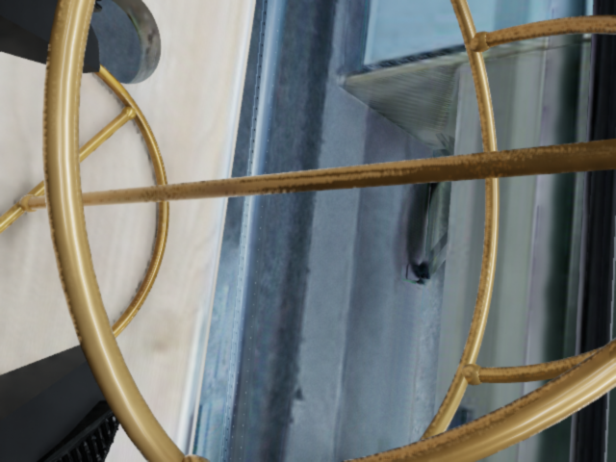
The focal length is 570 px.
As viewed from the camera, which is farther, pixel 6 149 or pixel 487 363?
pixel 487 363

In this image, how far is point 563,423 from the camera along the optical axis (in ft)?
3.554

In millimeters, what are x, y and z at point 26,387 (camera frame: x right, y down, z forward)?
(-67, 37, 134)

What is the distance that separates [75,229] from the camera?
0.075 m

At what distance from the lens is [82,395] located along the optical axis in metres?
0.152

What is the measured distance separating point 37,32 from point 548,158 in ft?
0.384

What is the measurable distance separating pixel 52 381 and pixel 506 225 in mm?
1182

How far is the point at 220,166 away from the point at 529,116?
1050mm

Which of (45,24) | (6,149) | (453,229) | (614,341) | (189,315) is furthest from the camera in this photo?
(453,229)

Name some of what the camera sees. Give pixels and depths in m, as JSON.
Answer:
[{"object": "gold wire stand", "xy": [76, 273], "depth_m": 0.076}]

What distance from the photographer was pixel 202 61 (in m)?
0.330

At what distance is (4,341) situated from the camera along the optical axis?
242 millimetres

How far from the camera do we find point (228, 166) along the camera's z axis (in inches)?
13.69

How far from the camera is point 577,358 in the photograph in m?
0.149

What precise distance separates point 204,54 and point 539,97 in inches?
41.90

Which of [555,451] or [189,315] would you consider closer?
[189,315]

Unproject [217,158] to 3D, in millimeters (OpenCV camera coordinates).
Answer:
(-55, -44, 340)

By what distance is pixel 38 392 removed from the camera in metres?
0.130
